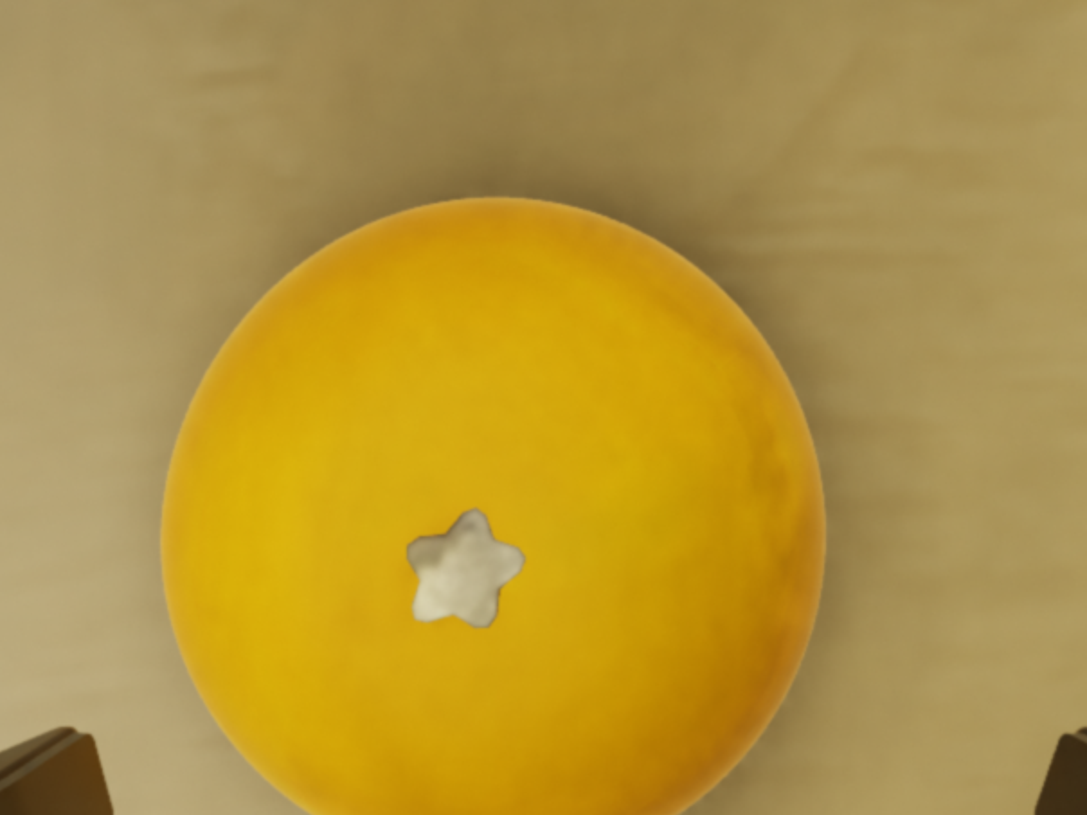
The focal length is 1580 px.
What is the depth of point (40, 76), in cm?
21.6
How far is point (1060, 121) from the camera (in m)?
0.218
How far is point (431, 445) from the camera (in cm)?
15.6
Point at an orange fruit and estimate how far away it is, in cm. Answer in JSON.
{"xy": [567, 504], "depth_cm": 15.5}
